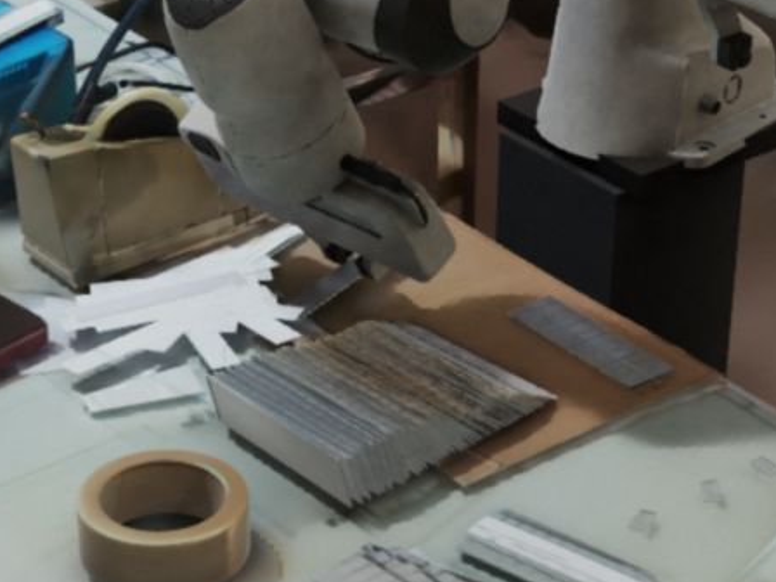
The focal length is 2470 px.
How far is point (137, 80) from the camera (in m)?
1.98
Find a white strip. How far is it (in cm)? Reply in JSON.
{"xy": [312, 298], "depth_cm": 171.1}
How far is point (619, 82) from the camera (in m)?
1.89
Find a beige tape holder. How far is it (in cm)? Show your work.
Pixel: (116, 193)
Endpoints: (17, 194), (233, 228)
Size in pixels = sqrt((233 - 17)**2 + (228 - 194)**2) = 219 px
Actual size ~ 16.5 cm
Distance from the camera = focal length * actual size / size in pixels = 2470 * 16.5 / 219 = 186.1 cm
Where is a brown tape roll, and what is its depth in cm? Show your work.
Pixel: (172, 478)
Endpoints: (76, 523), (248, 523)
Size in pixels = 248 - 76 = 172 px
Actual size ~ 10.0 cm
Distance from the camera = focal length * actual size / size in pixels = 2470 * 10.0 / 172 = 143.6 cm
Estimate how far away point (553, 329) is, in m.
1.69
